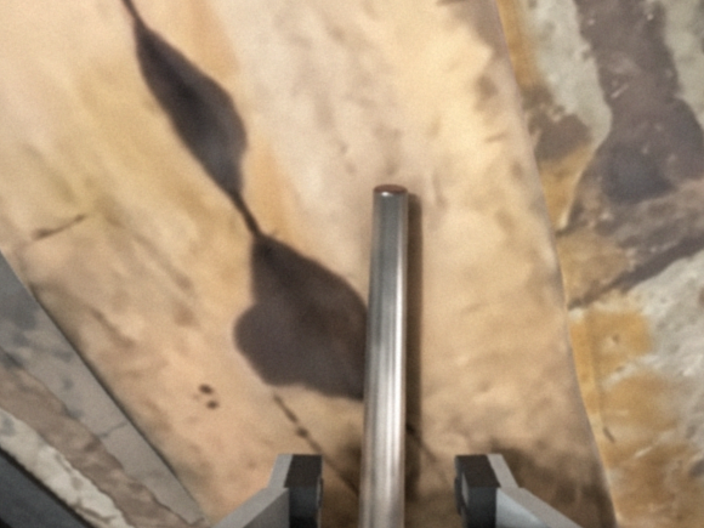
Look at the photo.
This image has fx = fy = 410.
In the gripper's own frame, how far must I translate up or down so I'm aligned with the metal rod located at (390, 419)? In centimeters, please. Go 1.4 cm up.
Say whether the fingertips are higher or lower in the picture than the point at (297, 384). In the picture, the fingertips appear lower than the point at (297, 384).
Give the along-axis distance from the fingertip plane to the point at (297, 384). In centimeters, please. Around 2.2 cm forward.
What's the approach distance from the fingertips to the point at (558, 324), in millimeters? 12 mm from the fingertips.
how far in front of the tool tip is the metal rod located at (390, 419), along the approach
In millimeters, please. Approximately 6 mm.
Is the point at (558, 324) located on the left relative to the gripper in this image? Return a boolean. false
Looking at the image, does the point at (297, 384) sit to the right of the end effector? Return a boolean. false
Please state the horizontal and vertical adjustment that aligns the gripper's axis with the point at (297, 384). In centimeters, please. Shift 3.3 cm left and 1.9 cm up.
